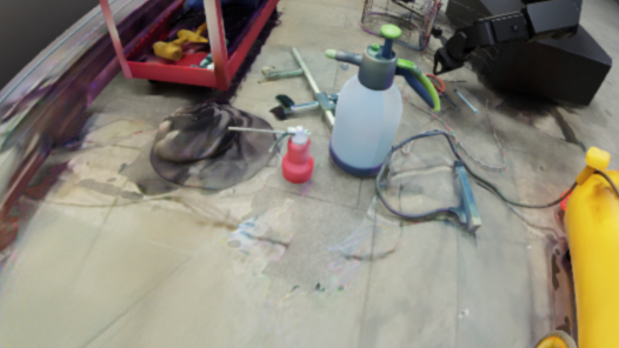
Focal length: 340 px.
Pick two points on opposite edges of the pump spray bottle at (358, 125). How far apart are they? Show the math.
Actual size ≈ 13.9 cm
Edge pixels: (334, 121), (396, 133)
Size in pixels = √((396 - 334)² + (133 - 121)²) = 63 px
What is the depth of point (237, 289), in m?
0.613
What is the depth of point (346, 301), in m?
0.588
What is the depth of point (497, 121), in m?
0.895
